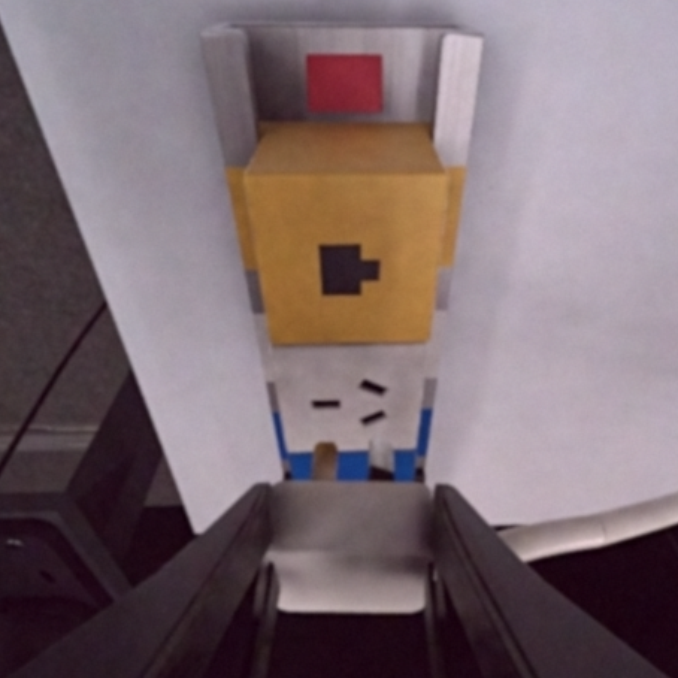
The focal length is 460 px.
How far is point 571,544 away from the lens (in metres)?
0.100

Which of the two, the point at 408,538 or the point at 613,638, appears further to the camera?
the point at 408,538

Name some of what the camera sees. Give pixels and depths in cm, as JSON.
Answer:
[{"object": "network outlet", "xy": [348, 191], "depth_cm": 10.1}, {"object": "socket", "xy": [320, 380], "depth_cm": 13.4}, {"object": "white power cord", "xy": [529, 536], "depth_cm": 9.9}, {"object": "white plug", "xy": [330, 542], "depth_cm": 8.6}]

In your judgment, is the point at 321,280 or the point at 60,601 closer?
the point at 321,280

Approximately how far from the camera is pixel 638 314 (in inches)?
7.17

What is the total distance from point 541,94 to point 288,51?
0.074 metres

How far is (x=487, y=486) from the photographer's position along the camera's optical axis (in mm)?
254

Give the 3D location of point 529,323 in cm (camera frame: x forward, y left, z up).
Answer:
(18.6, -8.0, 0.5)

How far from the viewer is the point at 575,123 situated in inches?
5.53

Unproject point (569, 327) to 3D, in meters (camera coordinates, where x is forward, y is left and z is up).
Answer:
(0.187, -0.098, 0.004)

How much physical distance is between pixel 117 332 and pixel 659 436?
0.944m

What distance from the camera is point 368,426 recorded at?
14.6 cm

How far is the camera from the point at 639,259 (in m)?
0.167

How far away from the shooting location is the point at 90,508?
13.48 inches

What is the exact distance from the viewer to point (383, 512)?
0.090 metres

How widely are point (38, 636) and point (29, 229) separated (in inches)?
29.19

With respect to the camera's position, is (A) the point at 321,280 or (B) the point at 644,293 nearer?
(A) the point at 321,280

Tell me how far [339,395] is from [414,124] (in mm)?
79
